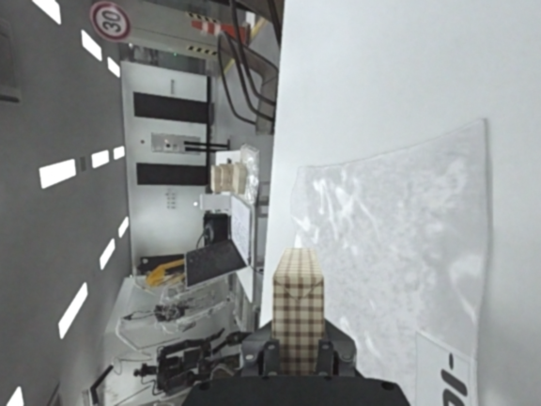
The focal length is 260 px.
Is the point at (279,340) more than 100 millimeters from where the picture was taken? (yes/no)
yes
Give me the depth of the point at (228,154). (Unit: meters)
Depth: 1.525 meters.
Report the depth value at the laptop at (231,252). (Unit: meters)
It's 1.204 meters away.
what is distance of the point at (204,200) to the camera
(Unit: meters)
1.416 meters, roughly.
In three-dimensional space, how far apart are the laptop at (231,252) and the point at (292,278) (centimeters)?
Roughly 107.5 centimeters in a straight line.
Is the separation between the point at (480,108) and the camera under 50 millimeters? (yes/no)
no
